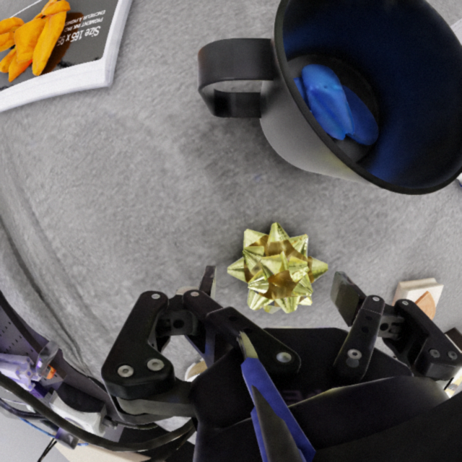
the spot at pixel (x=167, y=353) left-right offset from the gripper axis:
10 centimeters left.
fingertip line-up move for the spot at pixel (x=35, y=245):
23 centimeters left, 1 centimeter up.
viewer distance to the spot at pixel (x=366, y=215):
16 centimeters.
